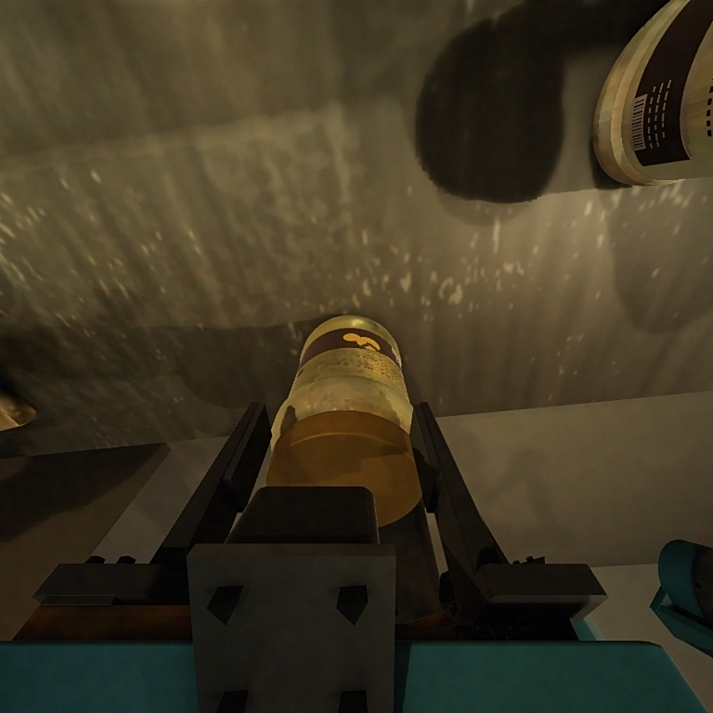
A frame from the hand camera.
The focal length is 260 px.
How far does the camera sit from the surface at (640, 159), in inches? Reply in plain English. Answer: Somewhere near 6.6 inches.
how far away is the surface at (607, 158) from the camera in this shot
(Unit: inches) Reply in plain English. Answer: Around 7.2 inches.
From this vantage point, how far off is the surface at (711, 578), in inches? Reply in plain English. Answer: Around 9.2 inches.
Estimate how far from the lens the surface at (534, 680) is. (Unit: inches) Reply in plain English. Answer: I'd say 1.8 inches.
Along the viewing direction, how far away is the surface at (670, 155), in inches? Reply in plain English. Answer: It's about 6.0 inches away.
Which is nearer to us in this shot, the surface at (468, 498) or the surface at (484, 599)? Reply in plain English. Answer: Closer: the surface at (484, 599)
